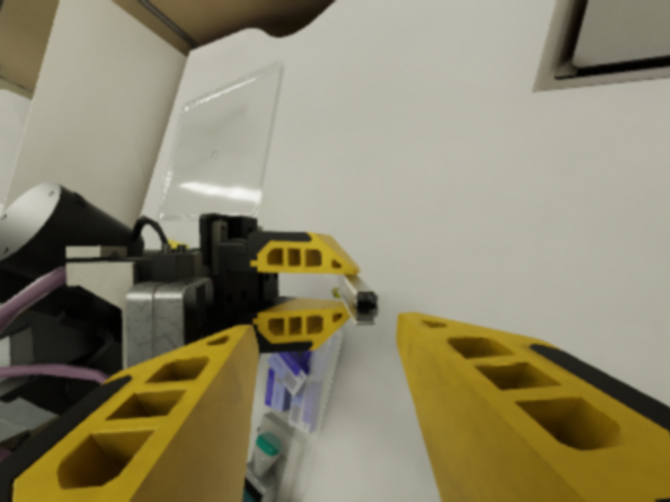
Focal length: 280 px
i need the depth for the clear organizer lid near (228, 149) 47.4 cm
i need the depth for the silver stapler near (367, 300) 13.7 cm
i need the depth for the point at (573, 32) 24.9 cm
